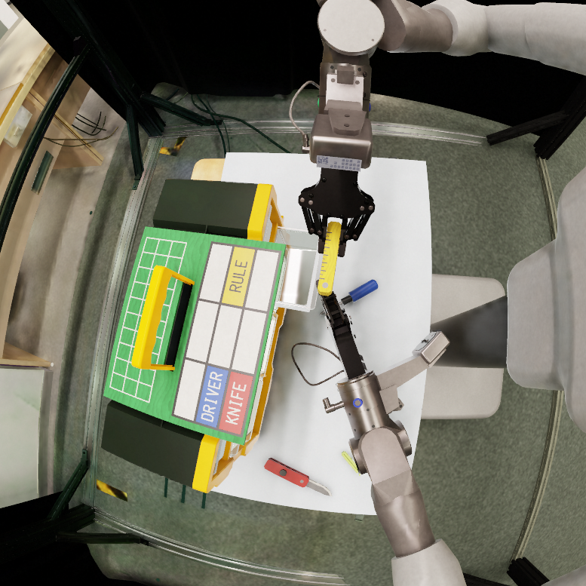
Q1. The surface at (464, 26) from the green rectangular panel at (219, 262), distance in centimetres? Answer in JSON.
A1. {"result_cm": 45.8}

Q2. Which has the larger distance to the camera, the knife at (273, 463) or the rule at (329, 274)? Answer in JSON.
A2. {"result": "knife"}

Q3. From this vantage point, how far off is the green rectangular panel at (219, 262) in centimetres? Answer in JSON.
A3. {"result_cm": 37.5}

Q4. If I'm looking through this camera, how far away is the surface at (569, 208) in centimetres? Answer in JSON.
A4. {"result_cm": 23.6}

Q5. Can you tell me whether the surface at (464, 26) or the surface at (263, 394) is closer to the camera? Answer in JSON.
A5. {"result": "surface at (464, 26)"}

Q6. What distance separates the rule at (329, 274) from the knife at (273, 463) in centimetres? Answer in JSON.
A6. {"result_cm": 43.0}

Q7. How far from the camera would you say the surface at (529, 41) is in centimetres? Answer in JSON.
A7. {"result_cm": 25.5}

